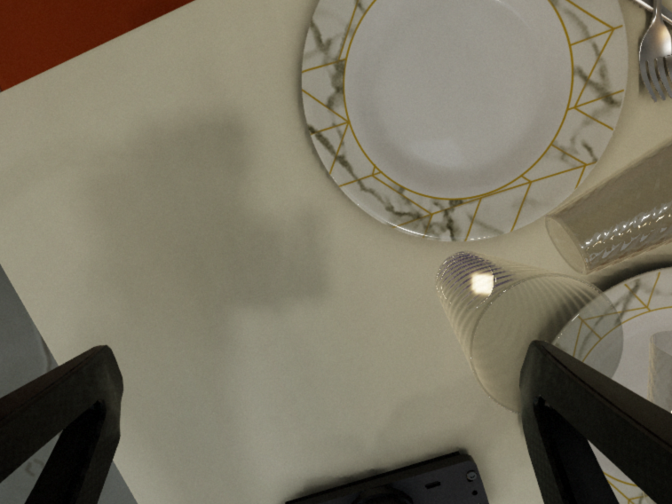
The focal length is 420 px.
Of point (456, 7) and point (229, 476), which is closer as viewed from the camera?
point (456, 7)

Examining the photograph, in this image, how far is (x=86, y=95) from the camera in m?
0.351

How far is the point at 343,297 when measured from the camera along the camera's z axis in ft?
1.247

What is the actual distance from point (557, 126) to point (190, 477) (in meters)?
0.466

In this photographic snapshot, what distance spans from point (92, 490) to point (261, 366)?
31.3 centimetres

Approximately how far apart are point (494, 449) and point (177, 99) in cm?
43.5

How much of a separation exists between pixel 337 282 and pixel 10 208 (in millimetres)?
298

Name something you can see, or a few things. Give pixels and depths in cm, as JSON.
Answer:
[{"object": "silver fork", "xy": [662, 43], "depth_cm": 33.7}]

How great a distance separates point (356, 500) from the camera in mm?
391

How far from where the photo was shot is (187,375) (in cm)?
39.5

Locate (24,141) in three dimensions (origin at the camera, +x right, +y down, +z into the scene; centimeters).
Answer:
(-26.8, -9.5, 35.9)

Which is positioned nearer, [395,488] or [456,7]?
[456,7]

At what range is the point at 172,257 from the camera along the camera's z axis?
1.231ft

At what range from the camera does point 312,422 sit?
1.320 feet

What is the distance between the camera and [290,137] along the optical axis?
356mm

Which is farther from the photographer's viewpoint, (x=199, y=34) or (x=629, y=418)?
(x=199, y=34)

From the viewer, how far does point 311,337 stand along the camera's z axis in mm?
387

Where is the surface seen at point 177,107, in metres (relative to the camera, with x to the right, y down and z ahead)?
(-0.134, -0.122, 0.352)
